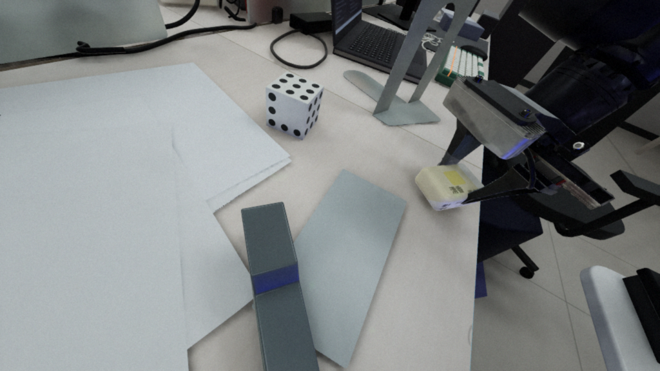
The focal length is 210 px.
The grey metal bookend seen at <396, 109> closer than point <150, 243>? (yes/no)
=> no
What depth does the camera see the grey stapler seen at <274, 256> at?
=> 5.0 inches
Out of the white dotted cube seen at <294, 118> and point <586, 3>, which is closer in?
=> point <586, 3>
Tell me which of point <136, 236> and point <300, 17> is more distant from the lens.
=> point <300, 17>
Which object lies further away from the lens, point <357, 77> or the grey flat plate seen at <337, 270>?
=> point <357, 77>
How long would a straight line from the grey flat plate seen at <337, 270> to point <136, 236> be?
=> 6.5 inches
What is the distance between the camera and point <137, 292>?
=> 5.8 inches
